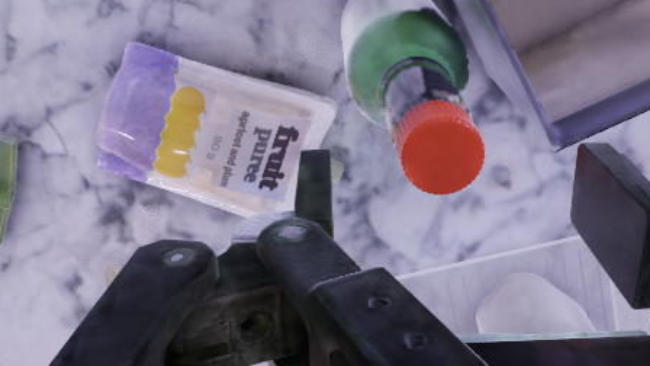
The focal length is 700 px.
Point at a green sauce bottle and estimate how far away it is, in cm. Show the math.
Position in the image: (386, 39)
Edges: (346, 82), (458, 34)
Span in the image = √((458 − 346)² + (82 − 34)²) = 122 px
Actual span ≈ 4.6 cm
Distance = focal length × actual span ÷ span in the image = 700 × 4.6 ÷ 122 = 26.4 cm
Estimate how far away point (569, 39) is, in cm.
34.6
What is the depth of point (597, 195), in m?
0.15
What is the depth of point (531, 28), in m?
0.36
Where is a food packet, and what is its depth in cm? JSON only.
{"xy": [155, 112], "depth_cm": 34.2}
